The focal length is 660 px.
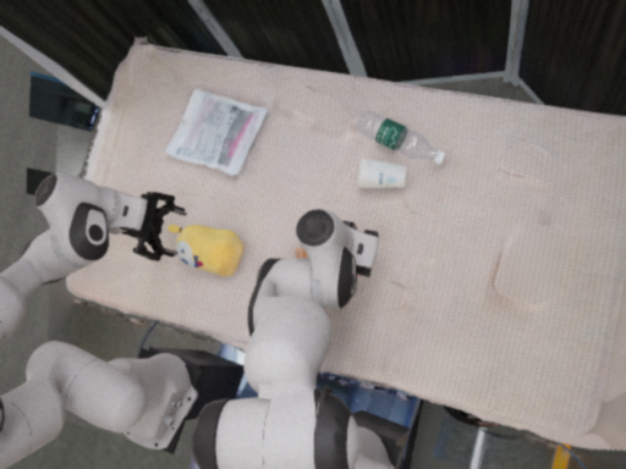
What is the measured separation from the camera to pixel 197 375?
1.570 metres

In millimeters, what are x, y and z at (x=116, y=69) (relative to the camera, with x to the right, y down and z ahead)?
(-566, -477, 1891)

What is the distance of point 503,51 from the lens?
2101 mm

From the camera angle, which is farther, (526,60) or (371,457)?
(526,60)

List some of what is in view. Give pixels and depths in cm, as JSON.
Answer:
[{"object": "white paper cup", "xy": [391, 171], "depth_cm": 150.9}, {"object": "clear plastic water bottle", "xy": [417, 144], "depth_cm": 150.3}, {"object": "yellow plush toy", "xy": [208, 254], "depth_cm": 155.5}]

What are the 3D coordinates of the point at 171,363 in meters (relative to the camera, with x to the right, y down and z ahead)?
(-0.334, 0.305, 1.551)

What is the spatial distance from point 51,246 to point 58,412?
11.86 inches

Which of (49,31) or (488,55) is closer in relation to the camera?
(49,31)

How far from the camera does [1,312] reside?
1021mm

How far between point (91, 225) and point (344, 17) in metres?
1.032

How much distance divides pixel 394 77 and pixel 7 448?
1709mm

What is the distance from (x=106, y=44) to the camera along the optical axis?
1.815 metres

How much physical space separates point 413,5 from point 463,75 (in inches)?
19.76

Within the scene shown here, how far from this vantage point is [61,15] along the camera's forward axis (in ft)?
5.352

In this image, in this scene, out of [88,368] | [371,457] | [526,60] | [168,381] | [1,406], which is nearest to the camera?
[1,406]

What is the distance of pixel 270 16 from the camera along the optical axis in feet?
6.691

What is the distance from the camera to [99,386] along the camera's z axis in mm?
1215

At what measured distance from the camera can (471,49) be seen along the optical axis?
6.839 feet
